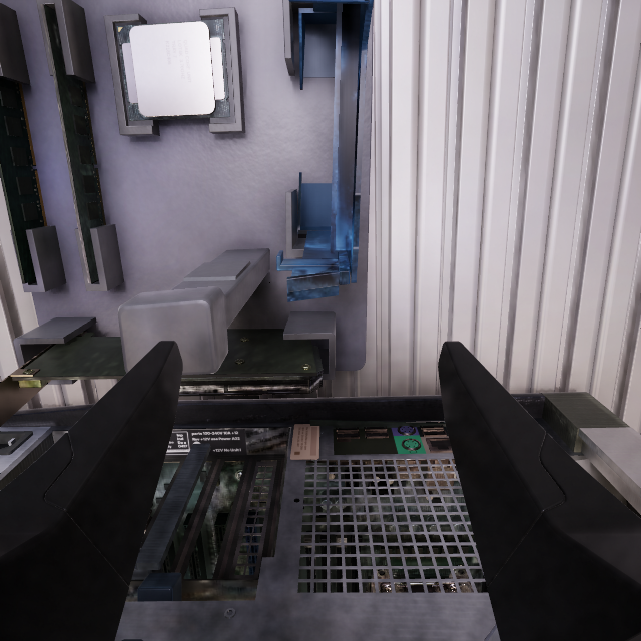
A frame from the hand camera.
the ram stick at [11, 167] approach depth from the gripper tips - 5.8 in
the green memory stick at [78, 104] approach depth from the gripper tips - 6.6 in
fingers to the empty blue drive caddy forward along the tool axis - 1.6 in
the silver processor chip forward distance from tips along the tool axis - 7.0 in
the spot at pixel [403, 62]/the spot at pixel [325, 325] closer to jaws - the spot at pixel [325, 325]
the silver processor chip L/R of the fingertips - left
